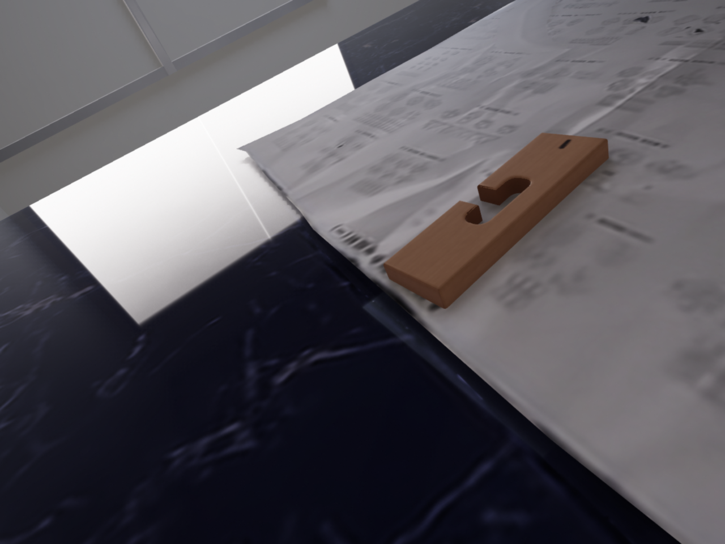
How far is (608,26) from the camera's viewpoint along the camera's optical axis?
0.278 metres

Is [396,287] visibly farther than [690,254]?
Yes

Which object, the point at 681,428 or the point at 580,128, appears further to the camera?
the point at 580,128

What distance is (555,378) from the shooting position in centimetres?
11.4

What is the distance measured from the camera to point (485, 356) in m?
0.127

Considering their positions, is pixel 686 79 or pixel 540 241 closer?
pixel 540 241

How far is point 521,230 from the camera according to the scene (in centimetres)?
15.7

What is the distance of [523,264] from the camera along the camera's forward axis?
149mm

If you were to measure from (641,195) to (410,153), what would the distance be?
11.7cm

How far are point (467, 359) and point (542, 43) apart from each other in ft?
0.826

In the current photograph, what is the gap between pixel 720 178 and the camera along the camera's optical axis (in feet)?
0.488

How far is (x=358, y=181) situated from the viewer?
24.0cm

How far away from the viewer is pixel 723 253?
0.126 metres

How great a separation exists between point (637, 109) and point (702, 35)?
0.237 feet

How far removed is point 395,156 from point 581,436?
17.7 cm

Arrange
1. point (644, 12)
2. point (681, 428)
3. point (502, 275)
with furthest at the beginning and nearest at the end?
point (644, 12)
point (502, 275)
point (681, 428)

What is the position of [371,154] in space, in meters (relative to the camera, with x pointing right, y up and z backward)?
(0.005, 0.065, -0.260)

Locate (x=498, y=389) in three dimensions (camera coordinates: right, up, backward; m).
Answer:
(0.034, -0.029, -0.118)

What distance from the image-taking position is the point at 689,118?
17.8 cm

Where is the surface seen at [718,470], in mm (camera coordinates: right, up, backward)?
(66, -37, -87)

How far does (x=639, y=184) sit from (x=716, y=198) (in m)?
0.023

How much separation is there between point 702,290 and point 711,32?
6.92 inches

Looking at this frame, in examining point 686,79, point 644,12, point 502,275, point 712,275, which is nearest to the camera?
point 712,275
